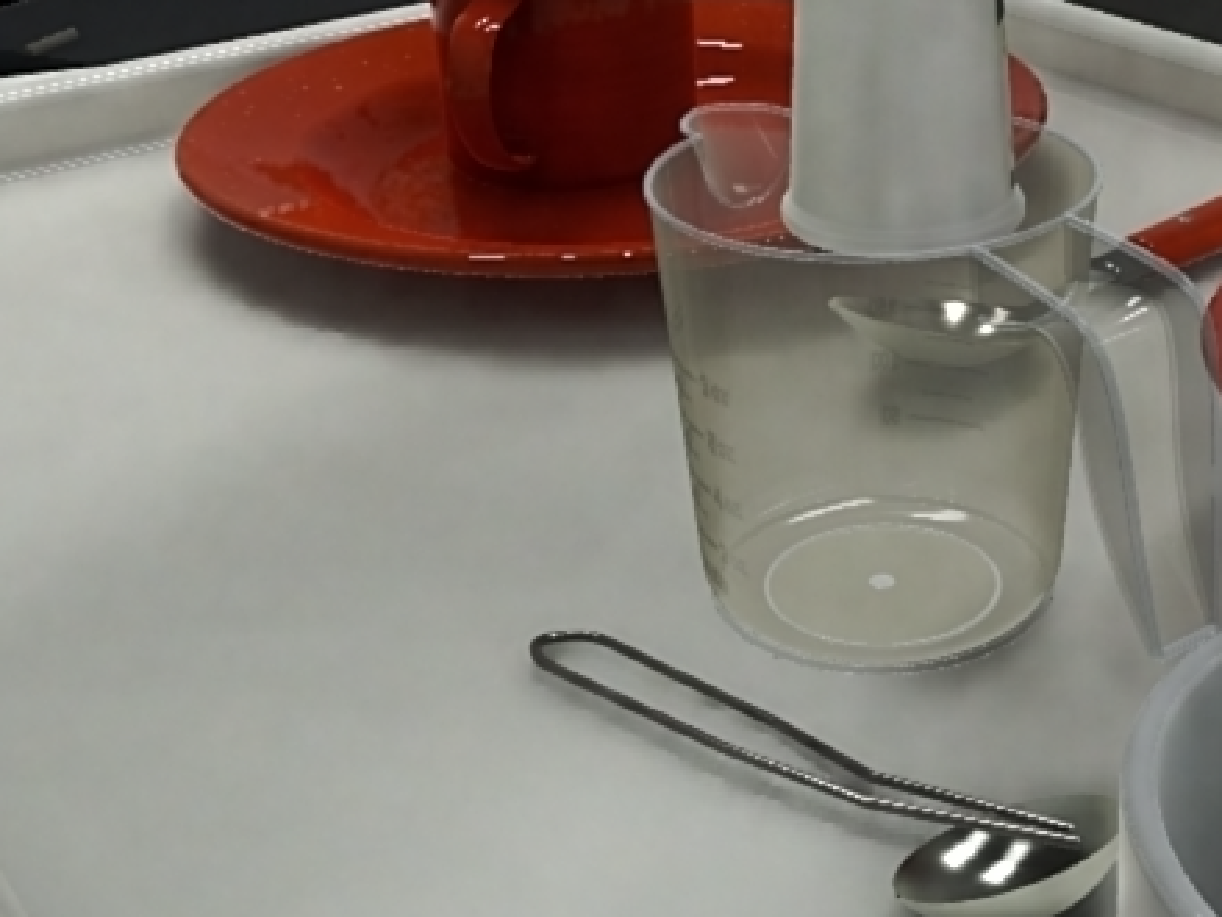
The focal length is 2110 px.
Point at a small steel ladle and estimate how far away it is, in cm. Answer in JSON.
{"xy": [1028, 868], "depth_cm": 32.8}
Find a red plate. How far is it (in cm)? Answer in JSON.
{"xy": [370, 140], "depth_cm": 66.8}
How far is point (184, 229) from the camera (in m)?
0.61
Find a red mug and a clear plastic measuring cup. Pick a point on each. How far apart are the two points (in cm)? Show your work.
Red mug: at (590, 79), depth ≈ 61.0 cm
Clear plastic measuring cup: at (840, 532), depth ≈ 36.7 cm
Gap in the image plane ≈ 11.4 cm
Depth gap = 61.0 − 36.7 = 24.3 cm
Straight-line distance = √(gap in the image plane² + depth gap²) = √(11.4² + 24.3²) = 26.8 cm
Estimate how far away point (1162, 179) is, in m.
0.63
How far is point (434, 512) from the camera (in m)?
0.45
